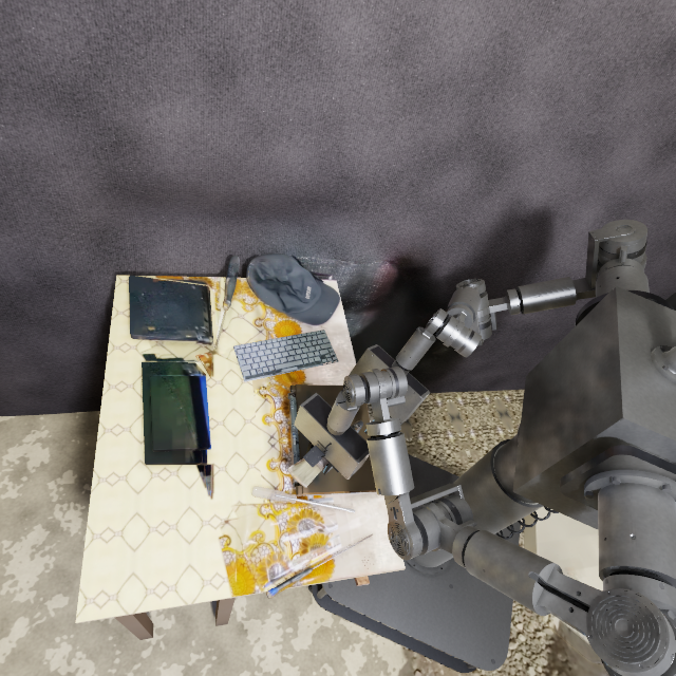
Can you tell me which is farther away, the dark grey cap at (x=293, y=283) or pixel (x=668, y=470)?
When the dark grey cap at (x=293, y=283) and pixel (x=668, y=470) are compared by camera distance, the farther is the dark grey cap at (x=293, y=283).
At what distance from the camera does the grey handled screwdriver at (x=229, y=287) appear?
The grey handled screwdriver at (x=229, y=287) has a depth from the camera of 4.3 ft.
Depth reading at the clear handled screwdriver at (x=279, y=498)?
By my estimate, the clear handled screwdriver at (x=279, y=498) is 3.3 ft from the camera.
How much further from the camera does the grey laptop keyboard at (x=264, y=361) appear to be than pixel (x=640, y=251)?
The extra depth of the grey laptop keyboard at (x=264, y=361) over pixel (x=640, y=251) is 0.8 ft.
Of pixel (x=645, y=524) and pixel (x=304, y=336), which has the smaller depth?
Pixel (x=645, y=524) and pixel (x=304, y=336) differ in depth, and the closer of them is pixel (x=645, y=524).
Which is at a greater distance from the camera, pixel (x=476, y=538) or pixel (x=484, y=617)?
Given pixel (x=476, y=538) and pixel (x=484, y=617), the farther one from the lens is pixel (x=484, y=617).
More than 2 ft between the camera and pixel (x=47, y=293)? Yes or no?
Yes.
